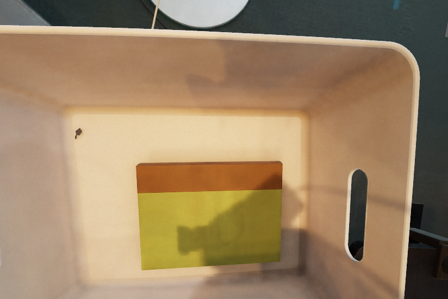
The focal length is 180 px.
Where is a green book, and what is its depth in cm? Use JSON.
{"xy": [197, 222], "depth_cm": 25.2}
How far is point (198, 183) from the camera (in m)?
0.247
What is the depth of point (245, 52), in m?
0.139
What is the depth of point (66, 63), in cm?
14.8
